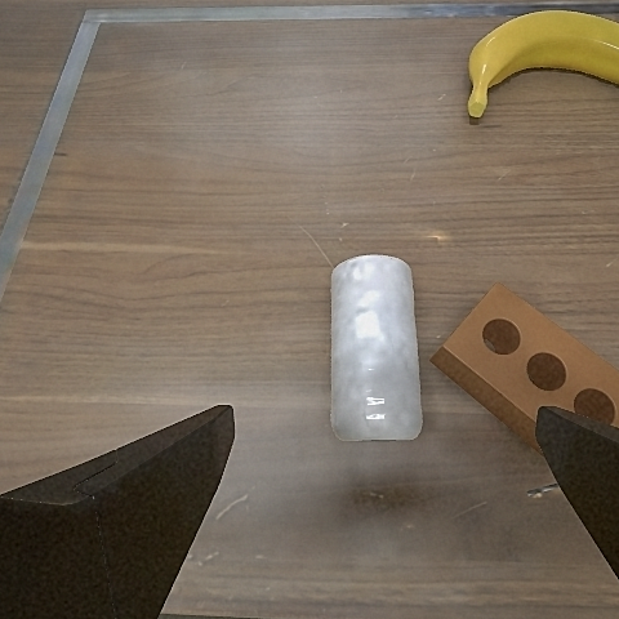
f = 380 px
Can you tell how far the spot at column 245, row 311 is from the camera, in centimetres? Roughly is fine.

26 centimeters

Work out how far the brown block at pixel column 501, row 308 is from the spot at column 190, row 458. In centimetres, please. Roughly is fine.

18 centimeters

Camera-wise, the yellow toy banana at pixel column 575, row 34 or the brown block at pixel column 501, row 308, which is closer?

the brown block

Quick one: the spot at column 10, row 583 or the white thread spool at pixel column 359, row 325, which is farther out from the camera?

the white thread spool at pixel column 359, row 325

